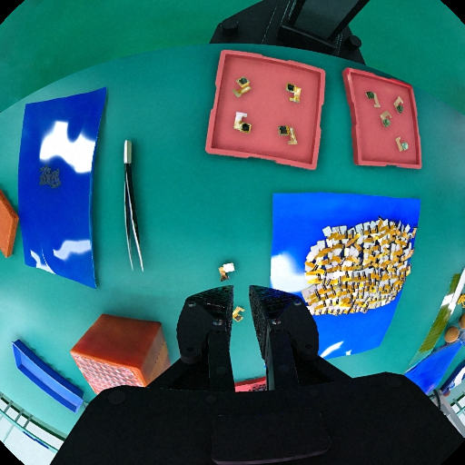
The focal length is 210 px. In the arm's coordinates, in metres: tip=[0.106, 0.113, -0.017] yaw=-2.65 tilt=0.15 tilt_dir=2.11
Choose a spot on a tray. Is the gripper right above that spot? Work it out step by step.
Tray: pixel (377, 148)
Going straight down, the gripper lands at: (239, 267)
Gap right in the picture ≈ 0.140 m
Gap up in the picture ≈ 0.127 m
Picture right, in the arm's axes = (cos(yaw), sin(yaw)) = (cos(-2.65), sin(-2.65)) = (-0.882, -0.472)
Picture up, in the arm's axes = (-sin(yaw), cos(yaw)) = (0.472, -0.882)
Move = gap right · picture right + gap up · picture up = 0.140 · (-0.882, -0.472) + 0.127 · (0.472, -0.882) = (-0.064, -0.178) m
Target = tip + move = (0.106, 0.113) + (-0.064, -0.178) = (0.042, -0.065) m
Length of the move = √((-0.064)² + (-0.178)²) = 0.189 m
Lined up (within 0.02 m)? 0.189 ≥ 0.02, so no
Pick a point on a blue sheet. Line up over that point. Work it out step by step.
Blue sheet: pixel (357, 301)
Going straight down, the gripper lands at: (239, 267)
Gap right in the picture ≈ 0.144 m
Gap up in the picture ≈ -0.049 m
Picture right, in the arm's axes = (cos(yaw), sin(yaw)) = (cos(-2.65), sin(-2.65)) = (-0.882, -0.472)
Picture up, in the arm's axes = (-sin(yaw), cos(yaw)) = (0.472, -0.882)
Move = gap right · picture right + gap up · picture up = 0.144 · (-0.882, -0.472) + (-0.049) · (0.472, -0.882) = (-0.150, -0.025) m
Target = tip + move = (0.106, 0.113) + (-0.150, -0.025) = (-0.044, 0.088) m
Length of the move = √((-0.150)² + (-0.025)²) = 0.152 m
Lined up before moving (within 0.02 m)? 0.152 ≥ 0.02, so no
